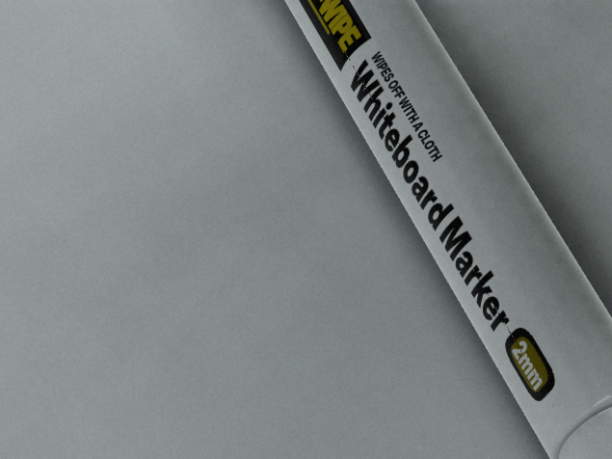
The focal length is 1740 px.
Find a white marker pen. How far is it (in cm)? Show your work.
Location: (368, 67)
Endpoints: (437, 265), (541, 204)
Size in the image = √((541 - 437)² + (265 - 204)²) = 121 px
Real size ≈ 1.5 cm
Depth = focal length × real size / size in the image = 1740 × 1.5 / 121 = 21.6 cm
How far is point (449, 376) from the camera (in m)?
0.21
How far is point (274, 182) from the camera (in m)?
0.23
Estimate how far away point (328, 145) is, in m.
0.23
